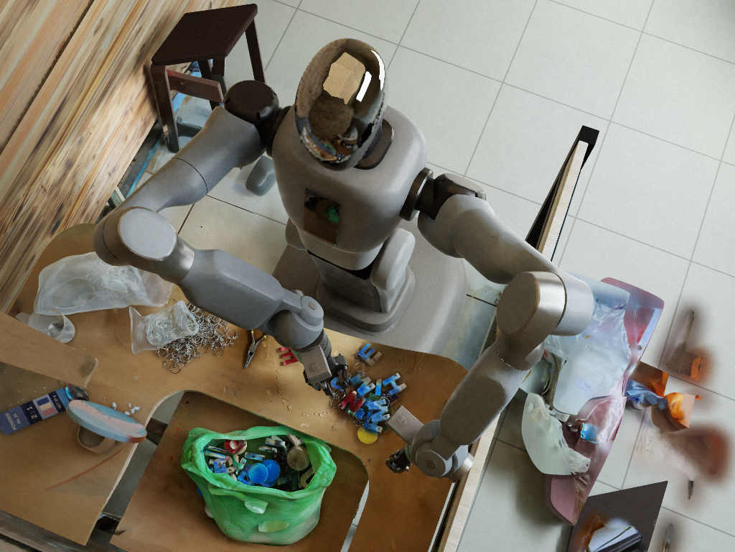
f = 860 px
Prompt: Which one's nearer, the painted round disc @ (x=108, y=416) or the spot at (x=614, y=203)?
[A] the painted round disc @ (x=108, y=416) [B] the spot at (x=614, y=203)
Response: [A]

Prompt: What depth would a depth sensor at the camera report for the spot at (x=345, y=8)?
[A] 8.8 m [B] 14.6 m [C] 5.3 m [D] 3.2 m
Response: [D]

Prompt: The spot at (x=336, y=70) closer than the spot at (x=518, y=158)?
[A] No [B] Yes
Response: [B]

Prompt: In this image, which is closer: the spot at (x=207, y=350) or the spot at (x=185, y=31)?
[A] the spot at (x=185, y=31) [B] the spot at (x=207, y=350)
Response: [B]

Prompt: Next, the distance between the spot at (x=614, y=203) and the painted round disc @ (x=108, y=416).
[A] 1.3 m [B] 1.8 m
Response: [B]

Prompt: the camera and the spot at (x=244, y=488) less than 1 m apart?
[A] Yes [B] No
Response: [B]

